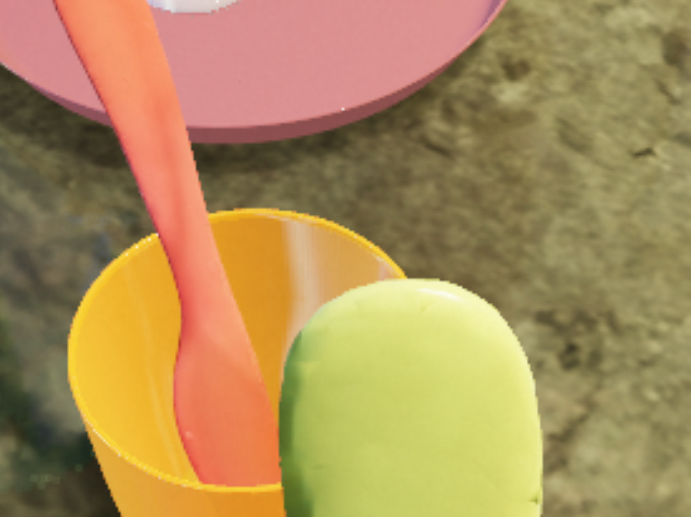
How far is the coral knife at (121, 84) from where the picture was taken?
360 mm
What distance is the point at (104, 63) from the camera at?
358 mm
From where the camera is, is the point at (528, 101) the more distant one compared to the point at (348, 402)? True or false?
True
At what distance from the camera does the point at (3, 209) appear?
494 mm
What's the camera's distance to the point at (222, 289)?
377 mm
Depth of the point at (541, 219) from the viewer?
490 mm
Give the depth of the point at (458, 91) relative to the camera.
525 mm
